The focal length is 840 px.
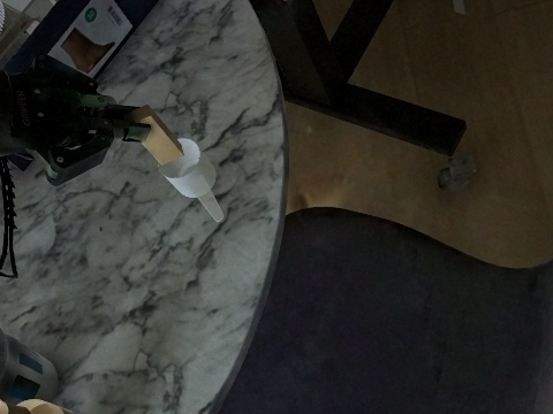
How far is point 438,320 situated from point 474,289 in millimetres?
59

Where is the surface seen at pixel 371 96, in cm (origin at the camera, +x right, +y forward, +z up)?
(18.4, 161.5, 21.5)

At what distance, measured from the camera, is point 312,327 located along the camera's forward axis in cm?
108.2

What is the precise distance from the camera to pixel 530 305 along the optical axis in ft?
3.175

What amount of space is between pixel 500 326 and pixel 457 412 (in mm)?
115

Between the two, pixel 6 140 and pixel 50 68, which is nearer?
pixel 6 140

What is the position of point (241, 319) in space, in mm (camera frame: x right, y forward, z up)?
(-33, 798, -107)

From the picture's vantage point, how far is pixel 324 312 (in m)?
1.085

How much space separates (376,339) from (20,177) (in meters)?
0.473

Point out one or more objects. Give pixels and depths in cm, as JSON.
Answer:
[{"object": "small plastic cup", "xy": [194, 171], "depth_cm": 83.3}, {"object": "wooden block", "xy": [164, 153], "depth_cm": 80.8}]

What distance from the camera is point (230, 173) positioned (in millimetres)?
873

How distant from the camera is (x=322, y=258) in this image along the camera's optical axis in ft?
3.642

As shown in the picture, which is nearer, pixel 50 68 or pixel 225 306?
pixel 50 68

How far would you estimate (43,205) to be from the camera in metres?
0.931

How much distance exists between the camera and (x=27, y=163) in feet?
3.143

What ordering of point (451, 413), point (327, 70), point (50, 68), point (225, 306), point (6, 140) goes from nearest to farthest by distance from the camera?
point (6, 140)
point (50, 68)
point (225, 306)
point (451, 413)
point (327, 70)

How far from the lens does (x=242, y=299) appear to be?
0.807m

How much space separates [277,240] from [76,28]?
33.1 cm
